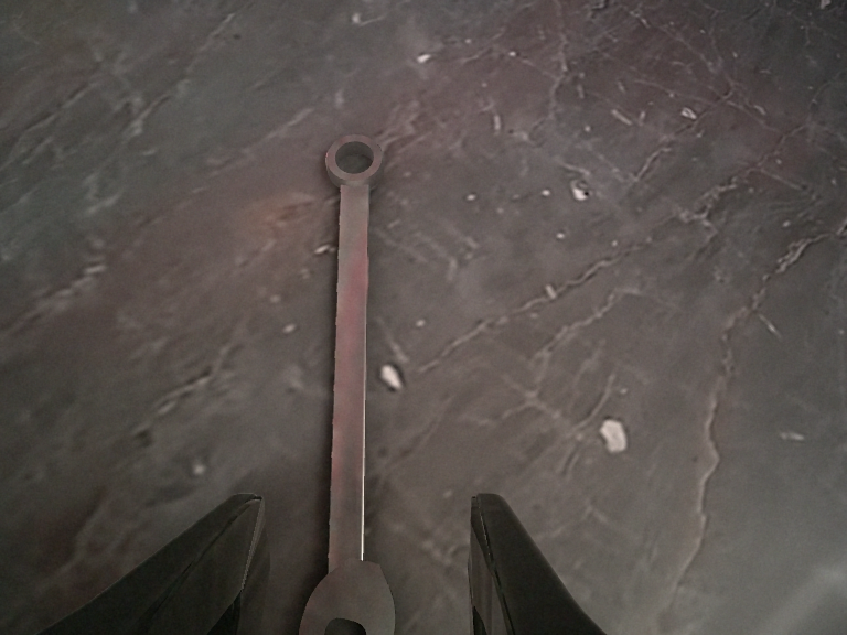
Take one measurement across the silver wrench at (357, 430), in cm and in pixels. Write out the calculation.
Physical size ≈ 12.6 cm
Edges: (347, 619), (374, 141)
Apparent size = √((374 − 347)² + (619 − 141)²) = 479 px
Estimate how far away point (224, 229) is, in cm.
17.5
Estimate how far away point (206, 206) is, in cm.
17.8
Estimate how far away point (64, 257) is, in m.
0.171
